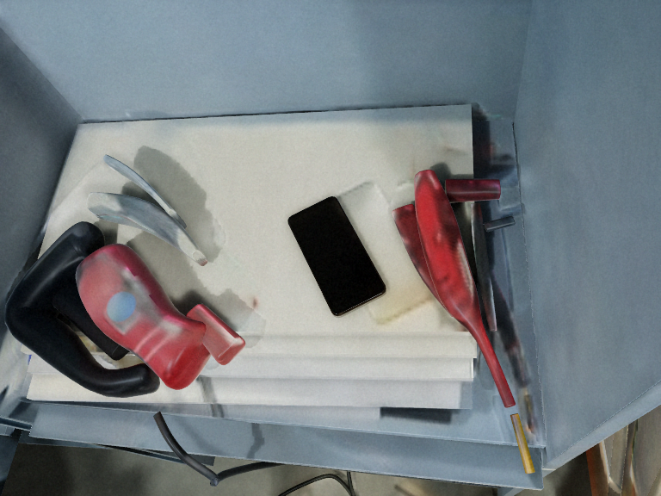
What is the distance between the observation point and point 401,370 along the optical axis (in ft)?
2.130

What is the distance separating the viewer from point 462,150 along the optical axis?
72.5 centimetres

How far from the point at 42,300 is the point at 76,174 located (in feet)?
0.693

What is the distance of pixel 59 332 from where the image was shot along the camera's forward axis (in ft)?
2.178

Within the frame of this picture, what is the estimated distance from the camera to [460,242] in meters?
0.636

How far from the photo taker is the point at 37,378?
29.35 inches

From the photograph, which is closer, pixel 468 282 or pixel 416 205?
pixel 468 282

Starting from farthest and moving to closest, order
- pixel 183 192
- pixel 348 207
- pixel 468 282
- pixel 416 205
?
1. pixel 183 192
2. pixel 348 207
3. pixel 416 205
4. pixel 468 282

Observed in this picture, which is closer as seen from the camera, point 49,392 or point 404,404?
point 404,404

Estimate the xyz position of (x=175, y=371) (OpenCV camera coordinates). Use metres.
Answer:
(-0.162, 0.129, 0.608)

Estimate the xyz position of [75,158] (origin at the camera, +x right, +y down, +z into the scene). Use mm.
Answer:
(-367, -128, 838)

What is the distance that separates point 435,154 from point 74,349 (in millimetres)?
483

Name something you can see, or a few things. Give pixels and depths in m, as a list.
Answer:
- black power cable (158, 415): 0.613 m
- black phone (340, 241): 0.690 m

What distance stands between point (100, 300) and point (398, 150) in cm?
39.9

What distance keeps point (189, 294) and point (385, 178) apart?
0.916 feet

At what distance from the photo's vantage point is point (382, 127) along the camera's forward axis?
76.3 cm

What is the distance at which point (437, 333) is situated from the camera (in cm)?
63.7

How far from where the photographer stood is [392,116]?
0.767 metres
